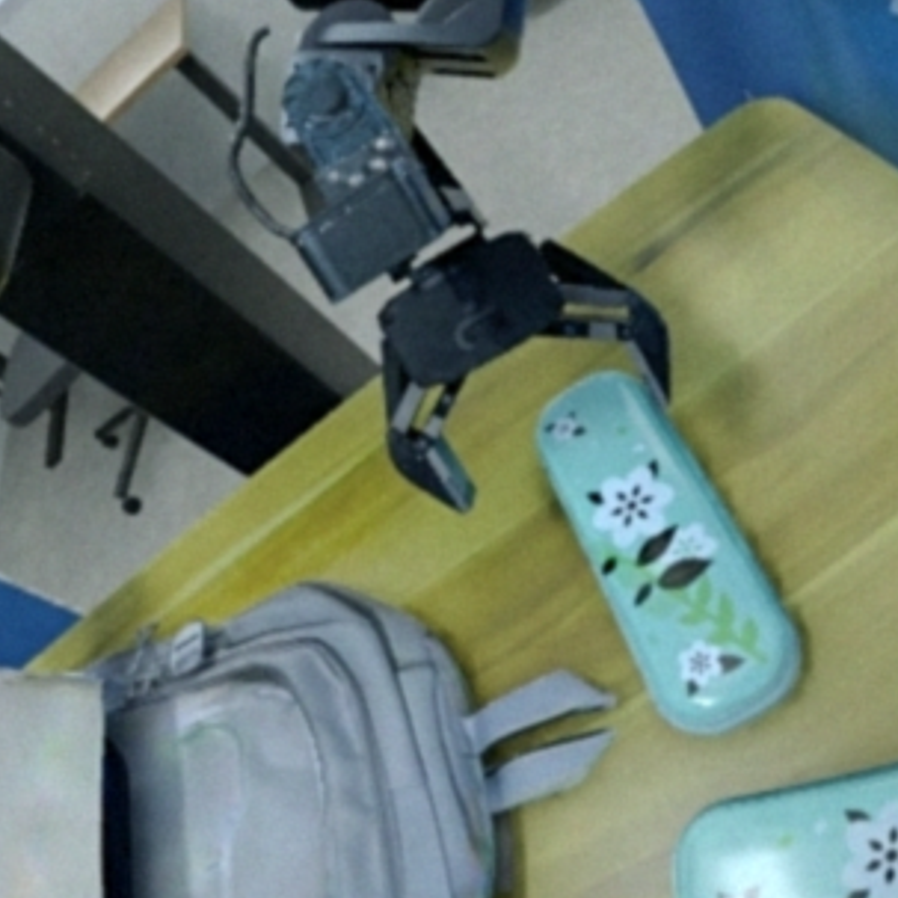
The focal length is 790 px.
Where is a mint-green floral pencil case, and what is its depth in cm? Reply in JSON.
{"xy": [686, 555], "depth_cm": 37.2}
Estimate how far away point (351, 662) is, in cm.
46.0
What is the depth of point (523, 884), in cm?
38.0
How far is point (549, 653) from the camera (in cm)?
43.8
